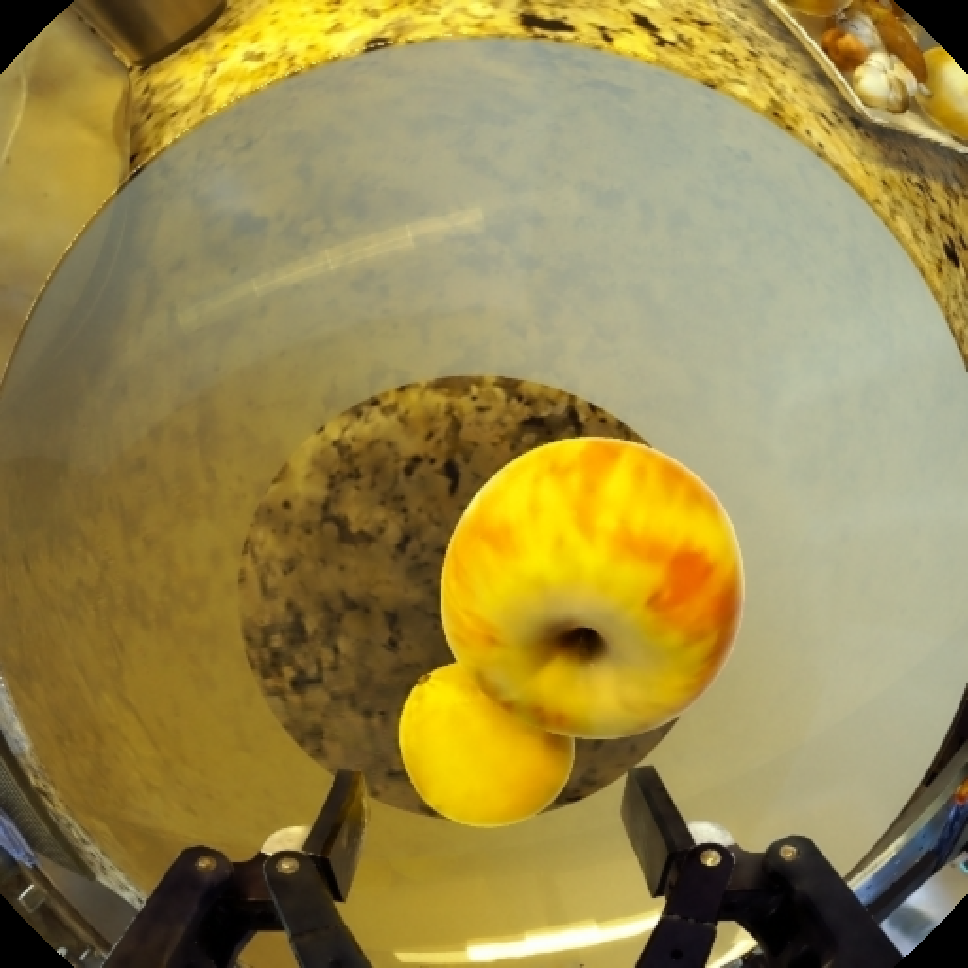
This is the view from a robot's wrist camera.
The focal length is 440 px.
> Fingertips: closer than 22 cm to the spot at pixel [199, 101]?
no
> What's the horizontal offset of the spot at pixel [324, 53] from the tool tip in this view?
left by 9.3 cm
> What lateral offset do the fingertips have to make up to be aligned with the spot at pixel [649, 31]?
right by 9.3 cm
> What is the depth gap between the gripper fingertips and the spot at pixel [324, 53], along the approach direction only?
4.2 cm
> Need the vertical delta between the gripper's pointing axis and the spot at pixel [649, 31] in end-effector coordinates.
up by 36.0 cm
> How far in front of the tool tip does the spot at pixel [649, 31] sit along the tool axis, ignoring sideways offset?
4.2 cm
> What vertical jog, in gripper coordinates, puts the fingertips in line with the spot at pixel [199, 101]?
up by 31.8 cm
